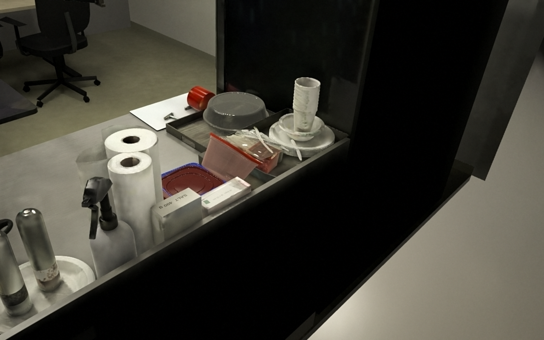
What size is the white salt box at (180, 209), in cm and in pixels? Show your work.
Real size ~ 13.2 cm
Edge pixels: (152, 226), (201, 198)
Size in pixels = sqrt((201 - 152)**2 + (226 - 198)**2) = 56 px
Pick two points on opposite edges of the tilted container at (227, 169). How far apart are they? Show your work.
Real size ~ 14.2 cm
Edge pixels: (206, 150), (246, 176)
Size in pixels = sqrt((246 - 206)**2 + (176 - 150)**2) = 48 px
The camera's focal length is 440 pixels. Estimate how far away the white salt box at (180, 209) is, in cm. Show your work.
Depth = focal length * real size / size in pixels = 440 * 13.2 / 56 = 103.7 cm
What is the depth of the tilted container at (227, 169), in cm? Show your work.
Depth = focal length * real size / size in pixels = 440 * 14.2 / 48 = 130.2 cm
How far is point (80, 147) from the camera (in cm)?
153.4
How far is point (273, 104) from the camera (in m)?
1.76
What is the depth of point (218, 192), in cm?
117.9
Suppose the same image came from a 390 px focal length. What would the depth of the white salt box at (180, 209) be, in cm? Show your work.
Depth = focal length * real size / size in pixels = 390 * 13.2 / 56 = 91.9 cm
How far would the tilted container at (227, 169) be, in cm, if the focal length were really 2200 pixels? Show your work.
Depth = focal length * real size / size in pixels = 2200 * 14.2 / 48 = 650.8 cm
